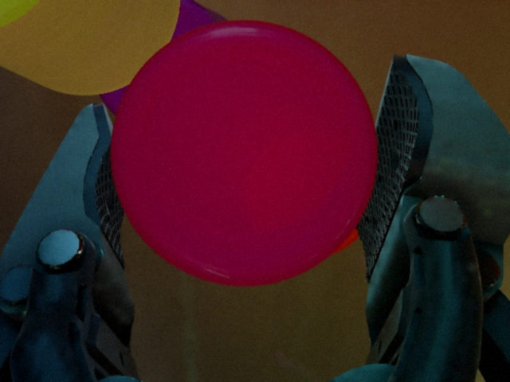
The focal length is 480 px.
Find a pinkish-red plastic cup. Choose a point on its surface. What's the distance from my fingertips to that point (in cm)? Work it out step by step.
Where the fingertips would meet: pixel (244, 99), depth ≈ 12.7 cm
Pinkish-red plastic cup: pixel (240, 117), depth ≈ 9.5 cm
Forward = object depth − fingertip depth = 9.5 − 12.7 = -3.2 cm
Right of the fingertips ≈ 0.0 cm
Down from the fingertips ≈ 1.0 cm
Total distance = √(forward² + right² + down²) = √((-3.2)² + 0.0² + 1.0²) = 3.4 cm
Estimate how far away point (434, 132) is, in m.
0.08
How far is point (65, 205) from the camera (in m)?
0.10
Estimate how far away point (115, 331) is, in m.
0.10
